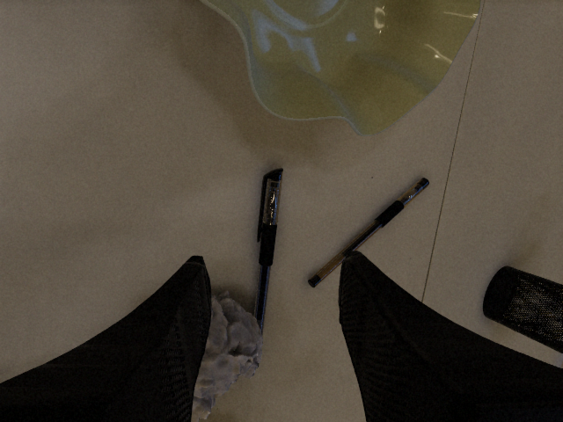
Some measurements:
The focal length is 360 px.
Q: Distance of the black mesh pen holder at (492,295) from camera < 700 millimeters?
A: yep
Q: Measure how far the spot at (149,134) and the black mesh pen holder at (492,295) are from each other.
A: 479 millimeters
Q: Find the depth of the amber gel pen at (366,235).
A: 306 millimeters
